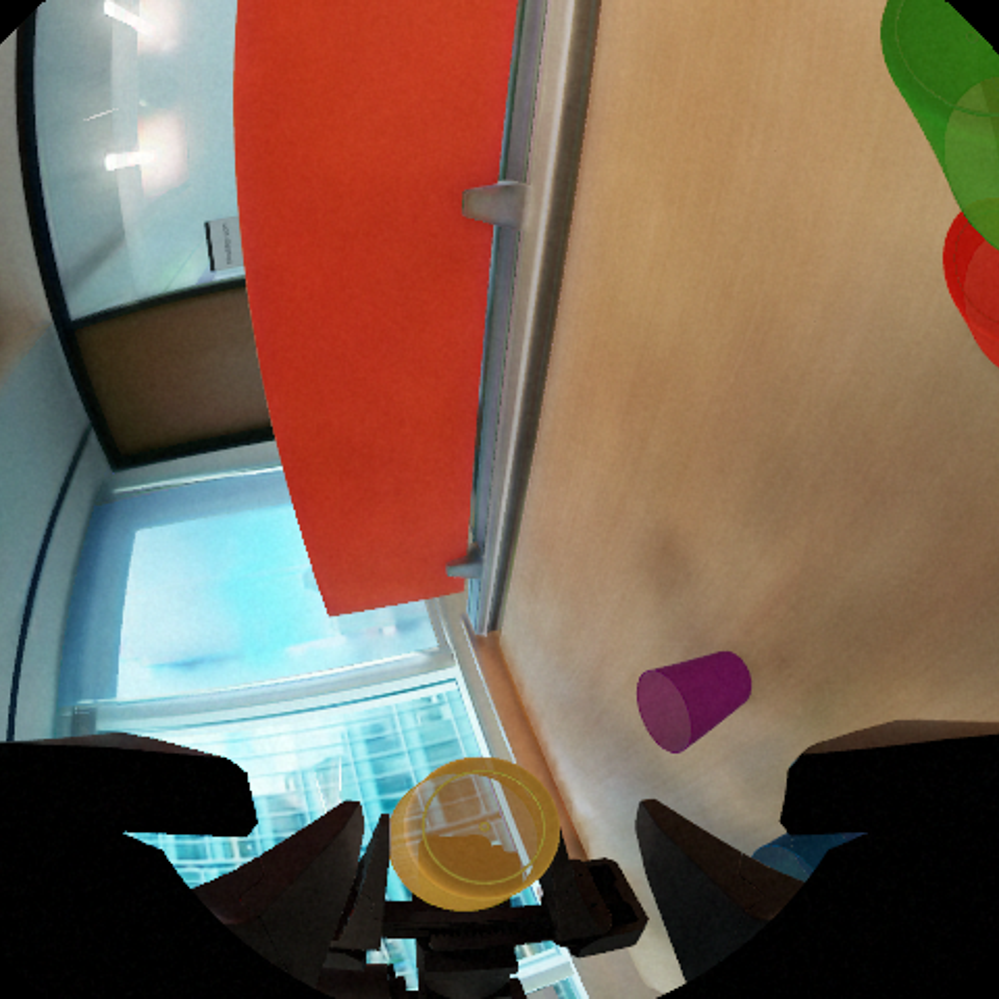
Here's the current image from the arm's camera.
Operator: From the tips of the fingers, how far is it to the yellow plastic cup at 471,831? (Unit: centimeters)
Robot: about 4.1 cm
Operator: vertical distance from gripper axis to the spot at 639,436 (end-effector frame)? (Unit: centimeters)
Robot: 13.6 cm up
Operator: Does the purple plastic cup at 712,679 appear on the left or right relative to the tool tip?
Robot: right
Operator: Distance between end-effector fingertips and the spot at 714,764? (Unit: centimeters)
Robot: about 41.1 cm
Operator: In a straight line, how far is the spot at 671,309 from the fingertips? (Unit: centimeters)
Robot: about 39.6 cm
Operator: Looking down the gripper's axis, how far ahead of the tips is the purple plastic cup at 712,679? (Unit: centimeters)
Robot: about 22.2 cm
Operator: Along the approach direction, how far must the gripper still advance to reach the spot at 639,436? (Unit: centimeters)
Robot: about 35.5 cm
Operator: gripper has to go right for the spot at 639,436? Write 1 for yes and 0 for no.
Robot: 1
